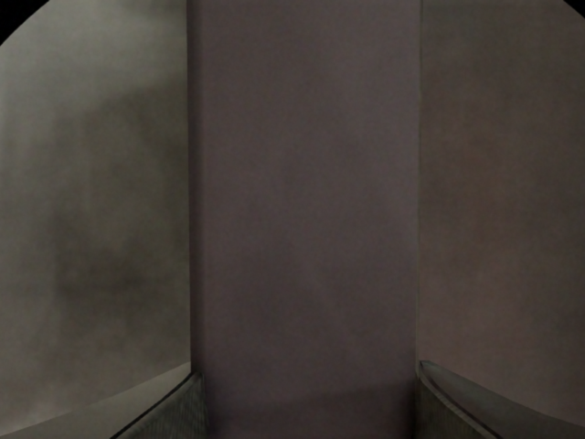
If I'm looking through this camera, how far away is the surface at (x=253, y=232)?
Roughly 3.6 inches from the viewpoint.
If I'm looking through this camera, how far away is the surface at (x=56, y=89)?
Roughly 6.5 inches from the viewpoint.
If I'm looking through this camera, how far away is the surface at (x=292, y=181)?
Roughly 3.6 inches from the viewpoint.
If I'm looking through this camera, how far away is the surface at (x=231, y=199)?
Roughly 3.6 inches from the viewpoint.
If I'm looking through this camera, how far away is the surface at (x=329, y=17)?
Roughly 3.5 inches from the viewpoint.
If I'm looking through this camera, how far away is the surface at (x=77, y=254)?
Roughly 7.3 inches from the viewpoint.
